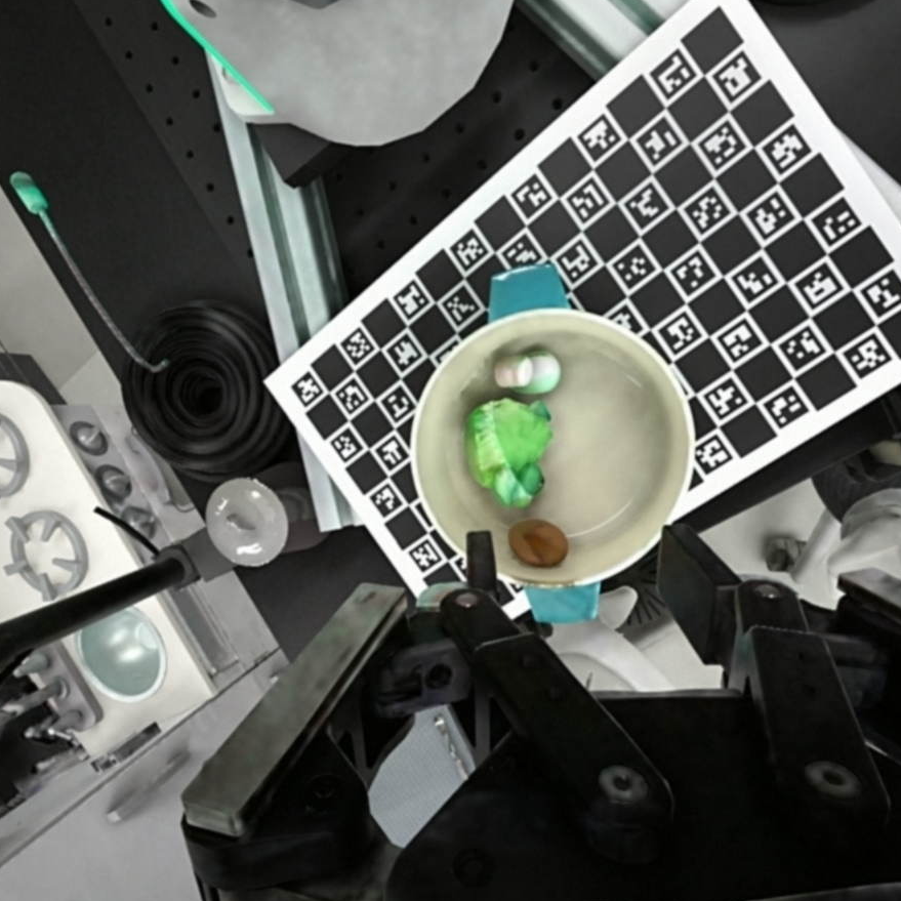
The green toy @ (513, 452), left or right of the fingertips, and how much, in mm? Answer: 7 to the left
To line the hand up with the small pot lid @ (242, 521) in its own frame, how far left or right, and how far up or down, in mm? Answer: 166 to the left, 60 down
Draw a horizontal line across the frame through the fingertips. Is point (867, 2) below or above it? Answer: above
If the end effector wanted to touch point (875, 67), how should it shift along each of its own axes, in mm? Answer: 181 to the right, 180 up, 212 forward
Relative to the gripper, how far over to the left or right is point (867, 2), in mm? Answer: 174 to the right
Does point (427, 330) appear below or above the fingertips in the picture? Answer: above
